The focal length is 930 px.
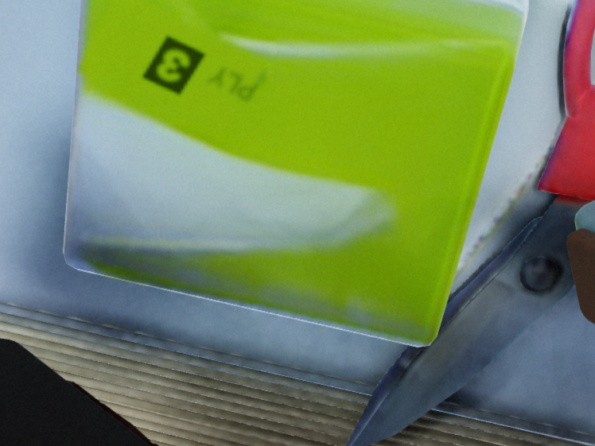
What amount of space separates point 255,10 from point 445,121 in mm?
47

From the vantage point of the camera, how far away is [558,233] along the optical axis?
0.256 m

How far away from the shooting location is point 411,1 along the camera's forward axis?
0.693ft

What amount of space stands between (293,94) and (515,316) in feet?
0.349

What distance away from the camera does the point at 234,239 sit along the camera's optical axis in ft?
0.718

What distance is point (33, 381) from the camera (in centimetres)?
9.0

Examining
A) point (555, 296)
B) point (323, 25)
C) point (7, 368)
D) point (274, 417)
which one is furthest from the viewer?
point (274, 417)

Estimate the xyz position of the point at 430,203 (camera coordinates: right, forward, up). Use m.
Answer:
(0.030, 0.210, 0.005)

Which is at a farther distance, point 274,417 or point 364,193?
point 274,417

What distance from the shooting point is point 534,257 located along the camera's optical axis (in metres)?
0.259

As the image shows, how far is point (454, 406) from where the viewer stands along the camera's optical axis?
28.9 cm

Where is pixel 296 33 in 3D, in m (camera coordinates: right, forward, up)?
(0.000, 0.198, 0.040)

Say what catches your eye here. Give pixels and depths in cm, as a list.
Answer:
- green tissue pack (316,148): 20.8 cm
- red handled scissors (578,168): 24.4 cm

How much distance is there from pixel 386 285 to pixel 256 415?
9.6 cm

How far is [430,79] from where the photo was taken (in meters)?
0.199

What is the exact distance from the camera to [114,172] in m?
0.216

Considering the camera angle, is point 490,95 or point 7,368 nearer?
point 7,368
